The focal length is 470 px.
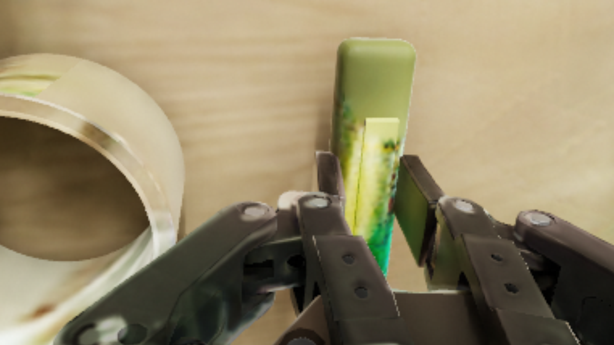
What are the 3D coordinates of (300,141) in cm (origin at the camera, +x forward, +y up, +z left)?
(18.8, 1.3, 0.3)

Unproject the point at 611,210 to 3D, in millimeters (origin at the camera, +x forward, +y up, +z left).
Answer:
(232, -17, -146)

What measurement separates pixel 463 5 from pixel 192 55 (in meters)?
0.103

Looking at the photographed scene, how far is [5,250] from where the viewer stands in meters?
0.183

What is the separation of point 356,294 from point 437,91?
122 millimetres

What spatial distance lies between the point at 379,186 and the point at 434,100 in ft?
0.166

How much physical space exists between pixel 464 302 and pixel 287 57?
0.357 feet

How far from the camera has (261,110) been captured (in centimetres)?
18.0

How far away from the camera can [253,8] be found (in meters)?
0.163

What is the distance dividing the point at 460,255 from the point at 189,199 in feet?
0.381

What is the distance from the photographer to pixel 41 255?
0.189 metres

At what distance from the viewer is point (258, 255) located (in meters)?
0.117

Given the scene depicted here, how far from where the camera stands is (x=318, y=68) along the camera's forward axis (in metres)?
0.177

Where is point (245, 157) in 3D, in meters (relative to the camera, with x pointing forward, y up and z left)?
(0.187, 0.007, 0.024)

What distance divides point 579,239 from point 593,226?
140mm

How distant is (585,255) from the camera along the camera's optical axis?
11.0cm

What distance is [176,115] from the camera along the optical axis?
0.174m

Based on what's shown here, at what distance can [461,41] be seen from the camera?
18.2 cm
